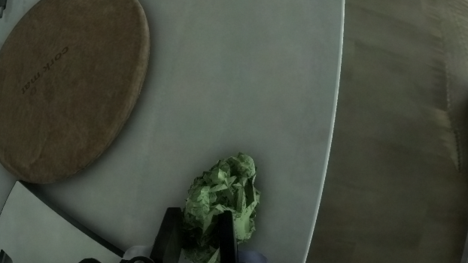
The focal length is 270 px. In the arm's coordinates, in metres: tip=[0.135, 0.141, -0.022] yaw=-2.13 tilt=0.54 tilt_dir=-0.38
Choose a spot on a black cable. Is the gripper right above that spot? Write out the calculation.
Black cable: pixel (2, 6)
Spot straight below the gripper: (210, 217)
Offset right in the image ≈ -0.260 m
Offset up in the image ≈ 0.211 m
Image right, in the arm's axes = (cos(yaw), sin(yaw)) = (cos(-2.13), sin(-2.13)) = (-0.531, -0.848)
Image up, in the arm's axes = (-sin(yaw), cos(yaw)) = (0.848, -0.531)
Move = offset right × image right + offset up × image up = -0.260 × (-0.531, -0.848) + 0.211 × (0.848, -0.531) = (0.317, 0.108) m
Target = tip + move = (0.135, 0.141) + (0.317, 0.108) = (0.452, 0.249) m
Length of the move = √(0.317² + 0.108²) = 0.335 m
Lined up (within 0.02 m)? 0.335 ≥ 0.02, so no
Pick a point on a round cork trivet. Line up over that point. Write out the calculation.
Round cork trivet: pixel (77, 99)
Spot straight below the gripper: (210, 217)
Offset right in the image ≈ -0.098 m
Offset up in the image ≈ 0.077 m
Image right, in the arm's axes = (cos(yaw), sin(yaw)) = (cos(-2.13), sin(-2.13)) = (-0.531, -0.848)
Image up, in the arm's axes = (-sin(yaw), cos(yaw)) = (0.848, -0.531)
Move = offset right × image right + offset up × image up = -0.098 × (-0.531, -0.848) + 0.077 × (0.848, -0.531) = (0.117, 0.042) m
Target = tip + move = (0.135, 0.141) + (0.117, 0.042) = (0.252, 0.183) m
Length of the move = √(0.117² + 0.042²) = 0.124 m
Lined up already (within 0.02 m)? 0.124 ≥ 0.02, so no
